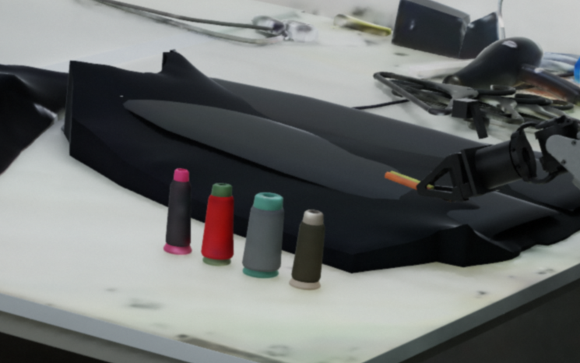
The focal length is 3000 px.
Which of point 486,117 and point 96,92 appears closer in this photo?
point 96,92

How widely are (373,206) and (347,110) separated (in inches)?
22.25

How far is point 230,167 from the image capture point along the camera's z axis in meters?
4.50

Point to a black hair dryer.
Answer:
(506,66)

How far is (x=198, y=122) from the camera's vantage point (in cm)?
465.6

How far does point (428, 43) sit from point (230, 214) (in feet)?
5.33

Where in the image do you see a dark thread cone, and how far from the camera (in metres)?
[309, 249], 4.078 metres

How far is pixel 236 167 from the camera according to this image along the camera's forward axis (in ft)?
14.78

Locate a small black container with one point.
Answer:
(427, 29)

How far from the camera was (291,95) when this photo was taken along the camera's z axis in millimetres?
4956

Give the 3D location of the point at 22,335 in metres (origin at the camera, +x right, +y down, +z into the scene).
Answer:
(-0.356, 0.204, 3.991)

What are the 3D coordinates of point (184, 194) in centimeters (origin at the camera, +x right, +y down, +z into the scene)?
(-14.6, 1.8, 418.1)

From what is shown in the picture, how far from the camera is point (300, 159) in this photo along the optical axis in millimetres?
4541

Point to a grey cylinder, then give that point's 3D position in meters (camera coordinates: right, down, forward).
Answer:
[262,221], at (-0.037, 0.055, 4.102)

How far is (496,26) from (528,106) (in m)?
0.50

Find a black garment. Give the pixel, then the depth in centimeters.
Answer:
(230, 131), 463.7 centimeters

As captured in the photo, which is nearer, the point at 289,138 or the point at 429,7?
the point at 289,138

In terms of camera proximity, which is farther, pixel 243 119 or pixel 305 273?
pixel 243 119

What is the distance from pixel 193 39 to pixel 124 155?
1.11 meters

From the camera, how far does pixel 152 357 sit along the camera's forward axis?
12.761 feet

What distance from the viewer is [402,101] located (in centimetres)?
526.3

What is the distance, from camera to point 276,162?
4.51 m
